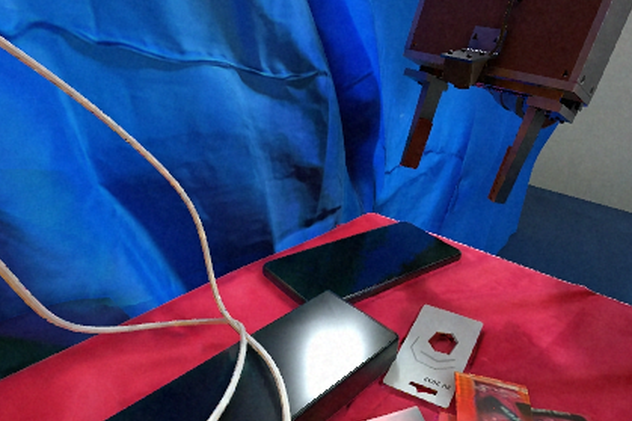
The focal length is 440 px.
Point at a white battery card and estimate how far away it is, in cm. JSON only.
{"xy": [433, 376], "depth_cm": 26.6}
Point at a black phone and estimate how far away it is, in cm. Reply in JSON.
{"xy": [395, 263], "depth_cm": 37.4}
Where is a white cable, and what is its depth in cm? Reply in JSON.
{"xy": [52, 76], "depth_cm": 18.7}
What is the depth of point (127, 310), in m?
0.328
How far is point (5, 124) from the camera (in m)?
0.242
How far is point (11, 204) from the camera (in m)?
0.265
